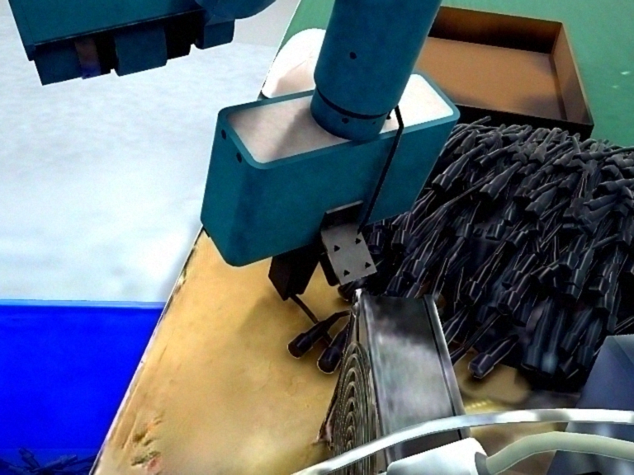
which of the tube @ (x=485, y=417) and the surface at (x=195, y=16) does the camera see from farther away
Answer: the surface at (x=195, y=16)
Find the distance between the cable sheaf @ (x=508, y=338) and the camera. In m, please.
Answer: 0.469 metres
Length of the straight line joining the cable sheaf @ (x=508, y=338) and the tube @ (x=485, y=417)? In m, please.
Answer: 0.266 metres
